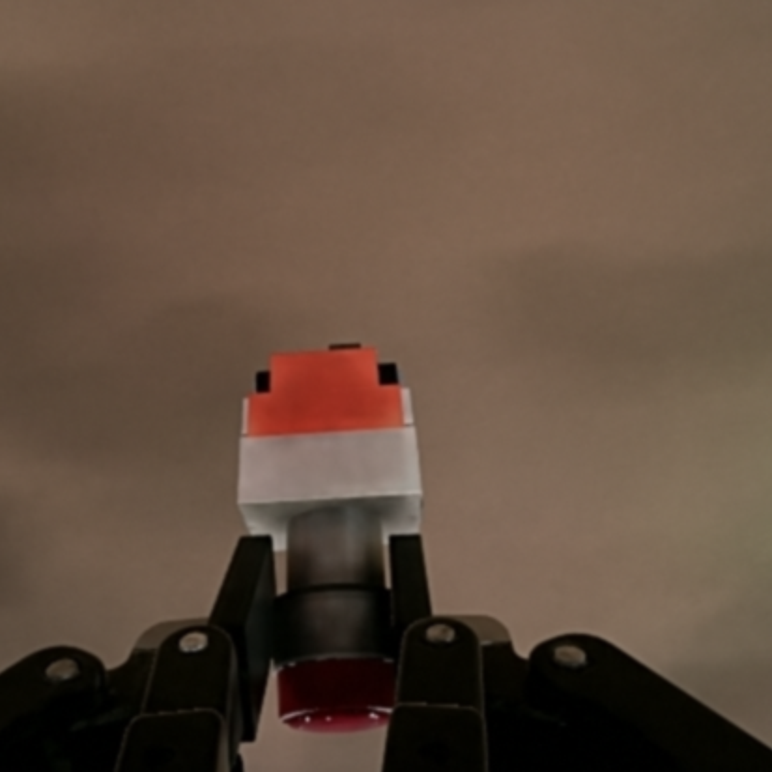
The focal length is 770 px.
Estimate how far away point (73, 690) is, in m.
0.107
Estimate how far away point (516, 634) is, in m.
0.371
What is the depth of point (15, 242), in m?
0.249
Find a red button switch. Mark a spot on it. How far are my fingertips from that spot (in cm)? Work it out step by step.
Where the fingertips would meet: pixel (336, 576), depth ≈ 16.4 cm
Red button switch: pixel (333, 458), depth ≈ 16.3 cm
Ahead = object depth − fingertip depth = 16.3 − 16.4 = -0.1 cm
Right of the fingertips ≈ -0.1 cm
Down from the fingertips ≈ -2.5 cm
Distance = √(ahead² + right² + down²) = √((-0.1)² + (-0.1)² + (-2.5)²) = 2.5 cm
